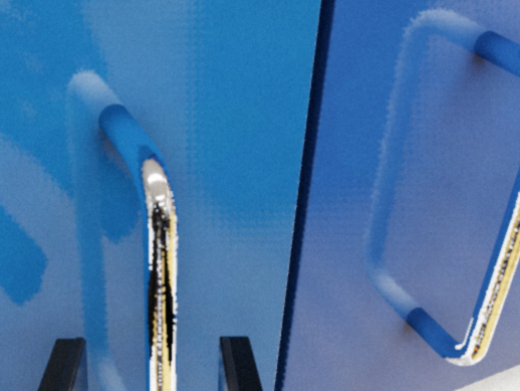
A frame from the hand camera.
Do you know how far the fingertips are from point (442,179)?
Answer:
roughly 11.0 centimeters
Do you know how far the fingertips are from point (246,215)?
Answer:
roughly 5.0 centimeters
Do you know how far the fingertips are from point (390,159)?
Answer:
roughly 9.2 centimeters
